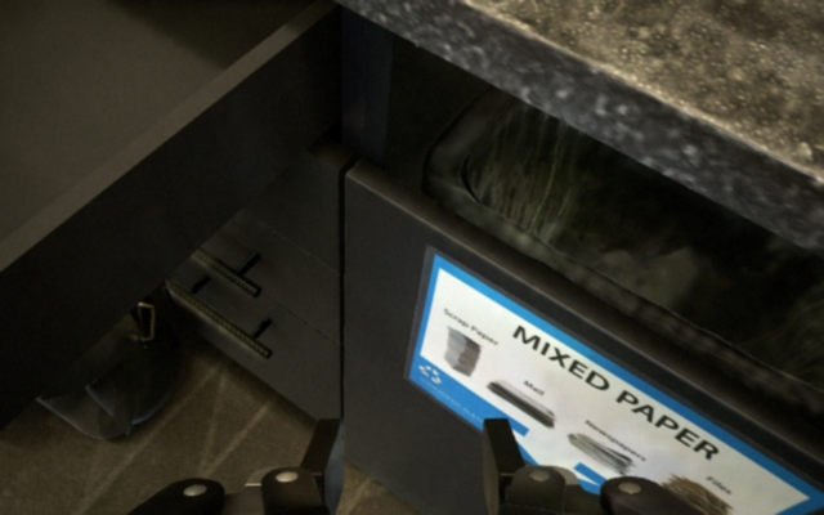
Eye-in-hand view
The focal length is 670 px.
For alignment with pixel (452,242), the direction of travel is right.
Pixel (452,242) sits 43.7 cm from the camera.
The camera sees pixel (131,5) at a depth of 49.7 cm.
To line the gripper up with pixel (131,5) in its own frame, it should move 20.7 cm left and 20.4 cm up.
